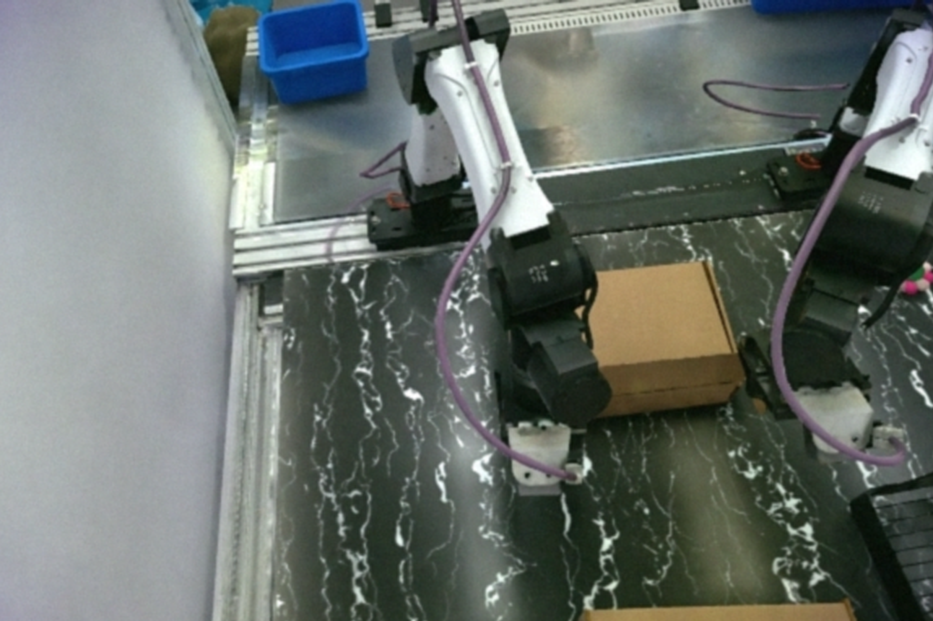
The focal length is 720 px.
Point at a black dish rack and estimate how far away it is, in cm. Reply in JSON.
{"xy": [872, 540], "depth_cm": 76.9}
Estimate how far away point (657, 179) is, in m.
1.11
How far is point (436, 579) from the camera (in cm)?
82.1
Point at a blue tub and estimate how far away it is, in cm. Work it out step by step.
Position in the image: (309, 59)
Opposite edges: (260, 61), (368, 42)
Size in pixels = √((368 − 260)² + (61 − 42)²) = 110 px
Actual size ≈ 18.9 cm
Distance = focal length × actual size ÷ size in pixels = 720 × 18.9 ÷ 110 = 123.7 cm
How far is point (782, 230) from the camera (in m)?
1.04
